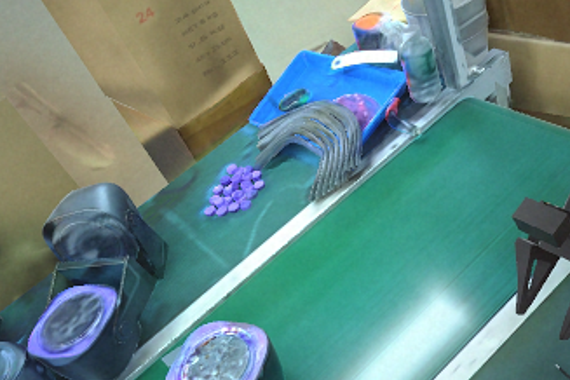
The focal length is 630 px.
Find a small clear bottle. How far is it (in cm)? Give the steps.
Location: (415, 65)
Edges: (410, 24), (428, 102)
Apparent size = √((428 − 410)² + (102 − 24)²) = 80 px
True size ≈ 15.9 cm
Depth = focal length × true size ÷ apparent size = 630 × 15.9 ÷ 80 = 125.2 cm
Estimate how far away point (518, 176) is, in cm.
111.0
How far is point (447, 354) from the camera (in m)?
0.915
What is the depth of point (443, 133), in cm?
125.0
